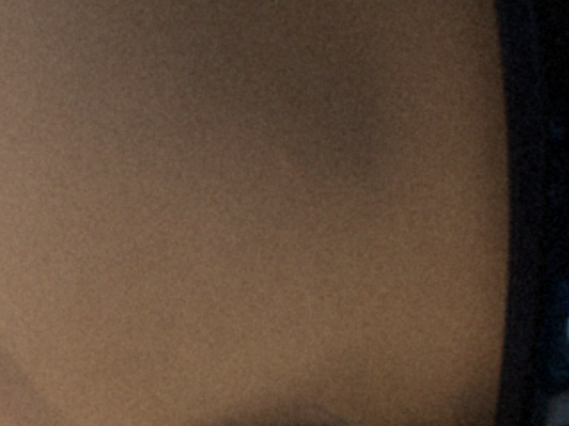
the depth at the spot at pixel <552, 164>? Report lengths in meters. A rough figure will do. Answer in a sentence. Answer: In camera coordinates, the spot at pixel <552, 164> has a depth of 0.08m.
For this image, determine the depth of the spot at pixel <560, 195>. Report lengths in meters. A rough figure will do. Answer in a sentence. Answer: The spot at pixel <560, 195> appears at a camera distance of 0.08m.
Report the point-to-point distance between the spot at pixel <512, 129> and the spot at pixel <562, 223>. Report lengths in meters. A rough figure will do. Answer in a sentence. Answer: The real-world distance between the spot at pixel <512, 129> and the spot at pixel <562, 223> is approximately 0.02m.
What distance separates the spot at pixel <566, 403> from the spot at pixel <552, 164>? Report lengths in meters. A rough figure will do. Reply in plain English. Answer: Straight-line distance, the spot at pixel <566, 403> to the spot at pixel <552, 164>: 0.05m.
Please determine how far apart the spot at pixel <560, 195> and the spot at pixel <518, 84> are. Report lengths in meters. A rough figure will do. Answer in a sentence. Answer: The distance separating the spot at pixel <560, 195> and the spot at pixel <518, 84> is roughly 0.02m.
